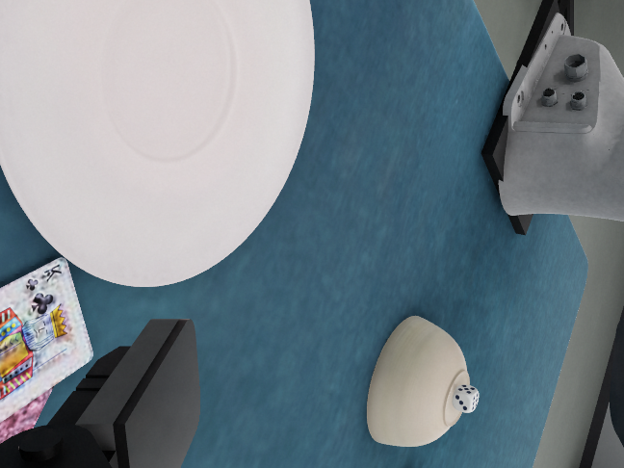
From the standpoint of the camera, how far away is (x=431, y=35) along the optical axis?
23.07 inches

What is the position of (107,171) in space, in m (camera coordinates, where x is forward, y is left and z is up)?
(0.343, 0.090, 0.028)

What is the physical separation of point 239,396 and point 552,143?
409 mm

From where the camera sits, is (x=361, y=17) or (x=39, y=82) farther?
(x=361, y=17)

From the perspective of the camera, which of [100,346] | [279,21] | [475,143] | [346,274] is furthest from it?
[475,143]

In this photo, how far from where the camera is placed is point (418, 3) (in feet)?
1.831

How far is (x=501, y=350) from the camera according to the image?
89.4cm

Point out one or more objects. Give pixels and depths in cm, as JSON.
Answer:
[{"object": "upturned bowl", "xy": [411, 396], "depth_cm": 60.7}, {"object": "white plate", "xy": [165, 175], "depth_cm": 37.3}]

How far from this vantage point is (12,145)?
0.969 ft

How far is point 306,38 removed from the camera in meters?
0.429

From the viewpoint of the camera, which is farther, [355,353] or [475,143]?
[475,143]

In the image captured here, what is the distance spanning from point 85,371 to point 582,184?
1.690ft

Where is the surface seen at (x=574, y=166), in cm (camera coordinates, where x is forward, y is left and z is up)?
(70.6, -25.4, 6.6)

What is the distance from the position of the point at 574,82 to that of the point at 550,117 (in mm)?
51

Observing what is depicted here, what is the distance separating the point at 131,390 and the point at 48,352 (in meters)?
0.252

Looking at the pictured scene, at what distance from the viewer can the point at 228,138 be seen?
1.326 feet

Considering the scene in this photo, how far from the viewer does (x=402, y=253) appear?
621 mm

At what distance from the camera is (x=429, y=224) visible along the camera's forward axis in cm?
65.4
